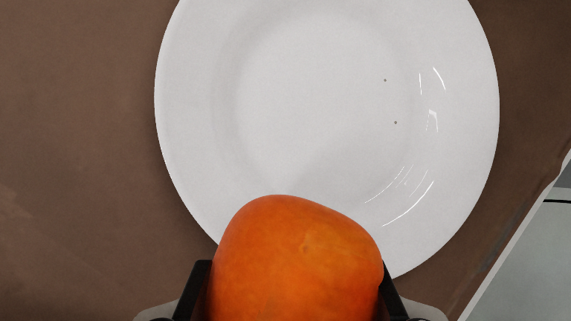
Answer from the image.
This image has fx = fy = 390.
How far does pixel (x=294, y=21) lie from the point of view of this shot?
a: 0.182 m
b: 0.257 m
b
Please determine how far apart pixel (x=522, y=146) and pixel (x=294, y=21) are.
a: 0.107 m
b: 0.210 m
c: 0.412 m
b
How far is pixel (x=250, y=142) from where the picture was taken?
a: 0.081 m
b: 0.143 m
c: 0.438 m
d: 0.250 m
d
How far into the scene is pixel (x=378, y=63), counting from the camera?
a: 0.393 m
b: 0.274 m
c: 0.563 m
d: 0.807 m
b
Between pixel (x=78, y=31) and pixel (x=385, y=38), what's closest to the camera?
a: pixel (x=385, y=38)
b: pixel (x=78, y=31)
b
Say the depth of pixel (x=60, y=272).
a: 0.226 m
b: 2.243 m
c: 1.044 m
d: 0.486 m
a
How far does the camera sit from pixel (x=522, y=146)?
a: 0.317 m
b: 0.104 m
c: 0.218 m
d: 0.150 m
a
